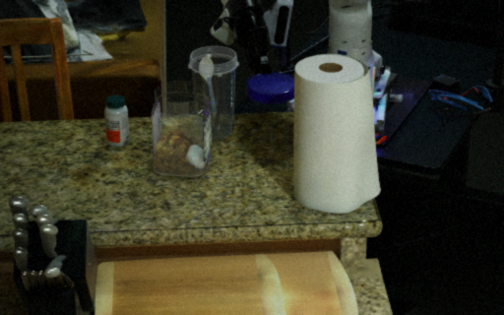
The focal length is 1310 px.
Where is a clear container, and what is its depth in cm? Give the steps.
Location: (192, 141)
Edges: (179, 79), (182, 176)
Size in pixels = √((182 - 179)² + (176 - 79)²) = 97 px
Physical size ≈ 20.4 cm
Depth = focal length × physical size / size in pixels = 1310 × 20.4 / 97 = 275.5 cm
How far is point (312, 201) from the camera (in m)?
2.60
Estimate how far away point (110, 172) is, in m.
2.75
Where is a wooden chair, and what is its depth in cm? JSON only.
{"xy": [20, 35], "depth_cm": 330.1}
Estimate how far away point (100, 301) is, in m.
2.49
